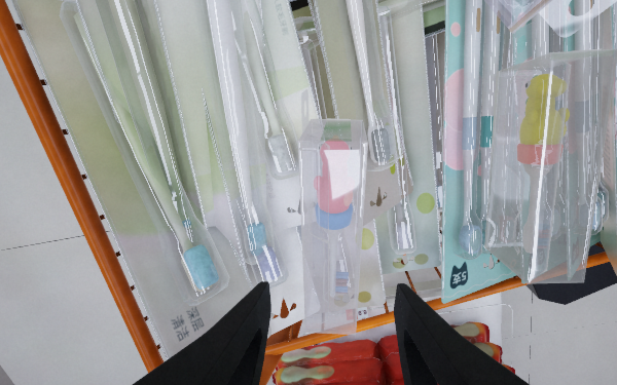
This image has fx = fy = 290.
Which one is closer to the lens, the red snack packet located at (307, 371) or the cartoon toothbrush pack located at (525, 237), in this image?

the cartoon toothbrush pack

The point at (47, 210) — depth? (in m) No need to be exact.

1.14 meters

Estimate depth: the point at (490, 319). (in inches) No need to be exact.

42 inches

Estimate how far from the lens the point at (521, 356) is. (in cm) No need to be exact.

121 centimeters

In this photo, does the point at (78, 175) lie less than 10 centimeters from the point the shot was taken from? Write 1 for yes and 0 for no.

0

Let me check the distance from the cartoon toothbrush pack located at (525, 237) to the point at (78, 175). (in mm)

256 millimeters

